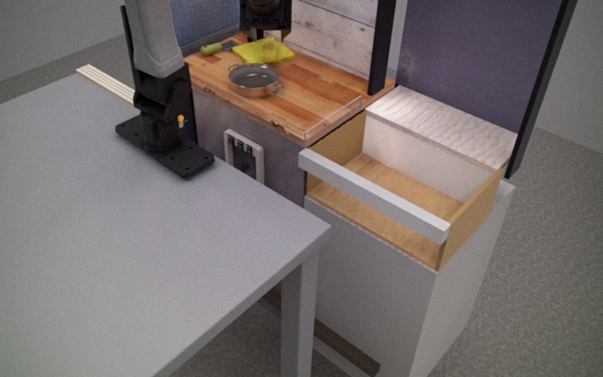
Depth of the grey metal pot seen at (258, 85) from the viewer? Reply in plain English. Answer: Its depth is about 118 centimetres.
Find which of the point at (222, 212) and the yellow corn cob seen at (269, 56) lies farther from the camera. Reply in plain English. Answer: The yellow corn cob seen at (269, 56) is deeper.
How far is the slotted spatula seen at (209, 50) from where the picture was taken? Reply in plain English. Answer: 127 centimetres from the camera.
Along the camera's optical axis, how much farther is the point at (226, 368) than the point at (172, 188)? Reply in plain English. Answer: Estimated 77 centimetres.
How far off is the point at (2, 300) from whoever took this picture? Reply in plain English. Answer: 75 centimetres, roughly.
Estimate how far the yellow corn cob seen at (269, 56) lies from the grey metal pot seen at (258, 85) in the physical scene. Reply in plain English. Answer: Roughly 8 centimetres in a straight line.
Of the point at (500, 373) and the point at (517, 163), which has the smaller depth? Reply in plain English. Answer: I'd say the point at (517, 163).
